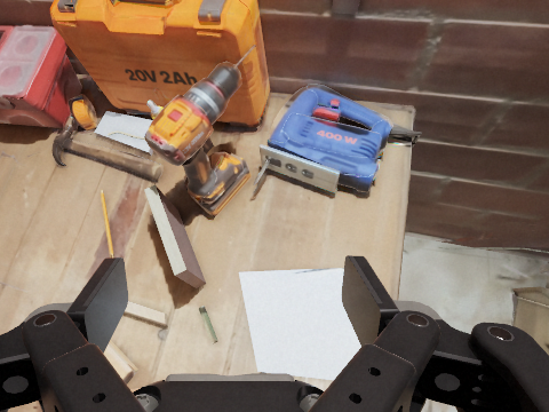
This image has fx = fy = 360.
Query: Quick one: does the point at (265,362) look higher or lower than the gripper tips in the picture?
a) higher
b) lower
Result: b)
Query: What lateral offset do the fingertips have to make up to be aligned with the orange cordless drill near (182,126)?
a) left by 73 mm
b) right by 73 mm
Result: a)
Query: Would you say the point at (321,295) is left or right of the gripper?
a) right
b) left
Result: a)
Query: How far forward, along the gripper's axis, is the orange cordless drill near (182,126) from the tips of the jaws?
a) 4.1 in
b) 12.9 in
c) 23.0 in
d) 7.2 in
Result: b)
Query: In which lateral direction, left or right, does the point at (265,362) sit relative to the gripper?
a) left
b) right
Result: b)
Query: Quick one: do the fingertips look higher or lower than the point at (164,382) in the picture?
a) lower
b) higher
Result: b)
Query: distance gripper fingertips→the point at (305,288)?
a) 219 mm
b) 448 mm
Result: b)
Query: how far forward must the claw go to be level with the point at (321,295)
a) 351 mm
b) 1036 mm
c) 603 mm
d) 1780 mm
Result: a)
